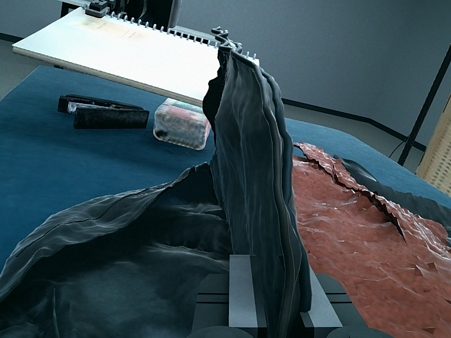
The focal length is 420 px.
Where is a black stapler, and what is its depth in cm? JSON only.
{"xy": [103, 114], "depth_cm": 54.8}
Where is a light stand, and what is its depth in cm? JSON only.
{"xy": [411, 135], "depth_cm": 126.8}
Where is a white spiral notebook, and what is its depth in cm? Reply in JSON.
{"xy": [101, 47], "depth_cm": 46.8}
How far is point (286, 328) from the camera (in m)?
0.073
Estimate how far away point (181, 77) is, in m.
0.451
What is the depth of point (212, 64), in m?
0.511
